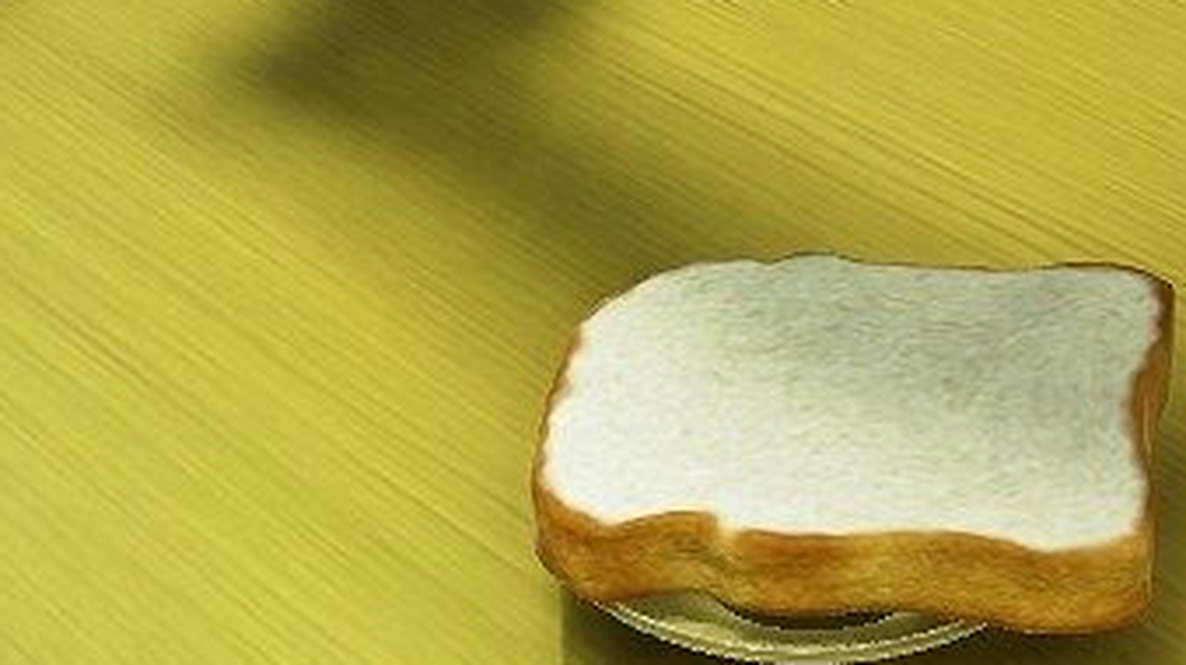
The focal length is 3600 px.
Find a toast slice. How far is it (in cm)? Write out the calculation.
Position in the image: (645, 477)
Endpoints: (546, 412), (1150, 453)
Span in the image = sqrt((1150 - 546)^2 + (453 - 412)^2) = 605 px
Actual span ≈ 10.1 cm
Distance from the camera = focal length * actual span / span in the image = 3600 * 10.1 / 605 = 60.1 cm
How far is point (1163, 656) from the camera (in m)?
0.60
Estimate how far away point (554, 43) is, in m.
0.80
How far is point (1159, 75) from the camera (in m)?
0.77
